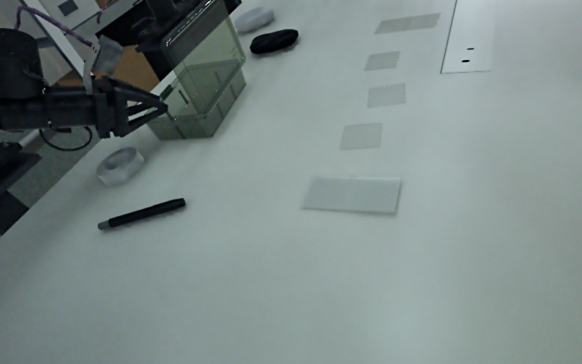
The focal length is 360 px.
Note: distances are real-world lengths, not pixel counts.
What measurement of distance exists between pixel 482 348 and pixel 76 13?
7.093ft

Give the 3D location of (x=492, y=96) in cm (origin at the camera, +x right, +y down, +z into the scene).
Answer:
(25.2, -10.6, 44.4)

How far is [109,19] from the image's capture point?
1880 millimetres

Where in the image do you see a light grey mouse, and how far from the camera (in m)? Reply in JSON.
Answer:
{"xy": [255, 16], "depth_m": 0.820}

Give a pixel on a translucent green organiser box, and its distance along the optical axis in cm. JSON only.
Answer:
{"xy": [199, 111], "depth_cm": 51.0}

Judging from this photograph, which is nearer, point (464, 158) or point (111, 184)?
point (464, 158)

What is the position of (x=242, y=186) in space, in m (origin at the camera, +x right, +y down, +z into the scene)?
(-0.063, 0.006, 0.461)

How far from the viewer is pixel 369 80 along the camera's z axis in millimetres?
550

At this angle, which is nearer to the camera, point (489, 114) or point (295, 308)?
point (295, 308)

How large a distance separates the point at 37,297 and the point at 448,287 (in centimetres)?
45.8

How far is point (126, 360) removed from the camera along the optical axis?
0.335 m

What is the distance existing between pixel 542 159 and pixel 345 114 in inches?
9.43

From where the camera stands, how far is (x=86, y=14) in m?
1.816

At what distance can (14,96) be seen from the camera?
1.404 feet

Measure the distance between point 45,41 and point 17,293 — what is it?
5.922 feet

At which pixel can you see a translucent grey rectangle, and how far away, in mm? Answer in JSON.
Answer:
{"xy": [386, 97], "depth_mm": 502}

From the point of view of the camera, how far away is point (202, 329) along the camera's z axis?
33.5 centimetres

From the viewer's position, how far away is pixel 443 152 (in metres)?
0.403

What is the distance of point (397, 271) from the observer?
0.320 meters

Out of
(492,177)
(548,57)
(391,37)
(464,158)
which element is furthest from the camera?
(391,37)

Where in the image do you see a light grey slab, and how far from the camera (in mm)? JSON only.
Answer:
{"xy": [377, 194], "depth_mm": 379}
